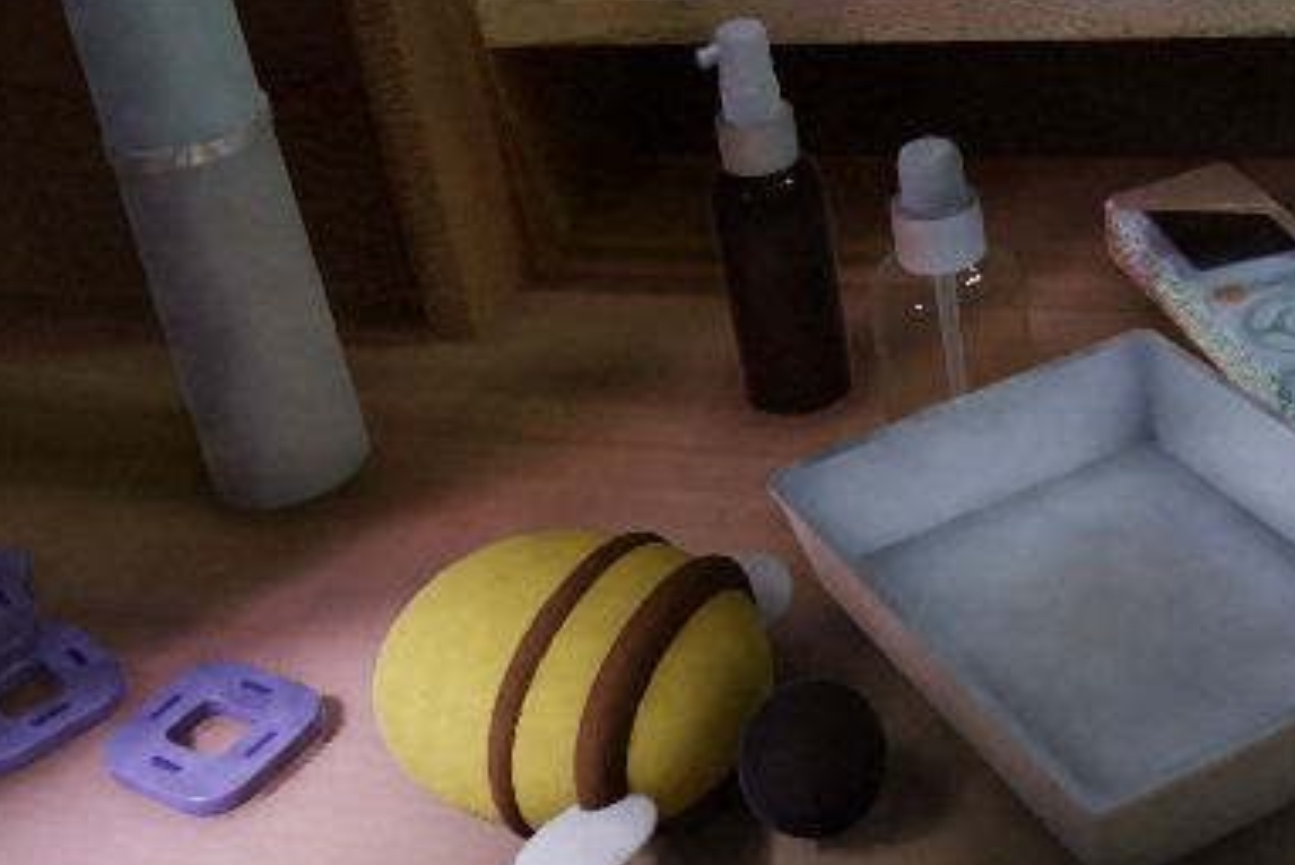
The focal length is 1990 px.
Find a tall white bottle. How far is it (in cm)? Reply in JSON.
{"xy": [208, 218], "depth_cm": 53.5}
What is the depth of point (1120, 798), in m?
0.382
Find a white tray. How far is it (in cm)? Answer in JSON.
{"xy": [1039, 558], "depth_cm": 49.9}
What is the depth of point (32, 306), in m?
0.731
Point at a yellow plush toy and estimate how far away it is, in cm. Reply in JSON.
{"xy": [574, 707], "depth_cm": 41.3}
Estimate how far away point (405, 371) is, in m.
0.643
